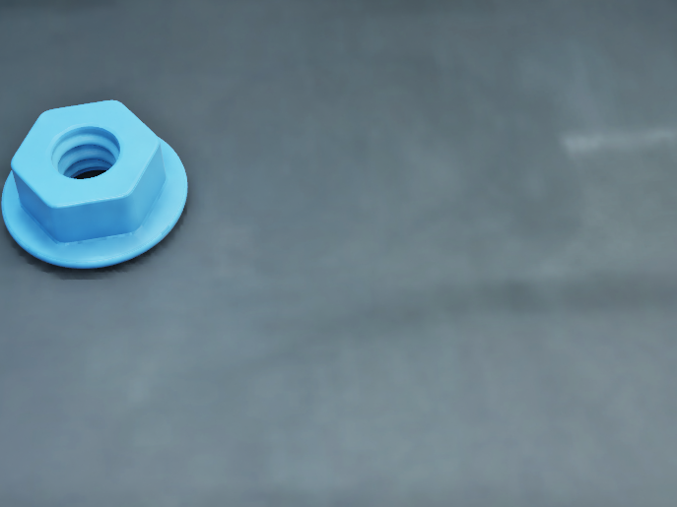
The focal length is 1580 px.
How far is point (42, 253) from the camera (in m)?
0.28
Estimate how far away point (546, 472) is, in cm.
24.8
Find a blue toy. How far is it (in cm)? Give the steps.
Position in the image: (63, 237)
Edge pixels: (31, 254), (146, 127)
Size in the image = √((146 − 31)² + (254 − 127)²) = 171 px
Physical size ≈ 3.1 cm
Distance from the camera = focal length × physical size ÷ size in the image = 1580 × 3.1 ÷ 171 = 28.6 cm
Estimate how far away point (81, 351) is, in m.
0.27
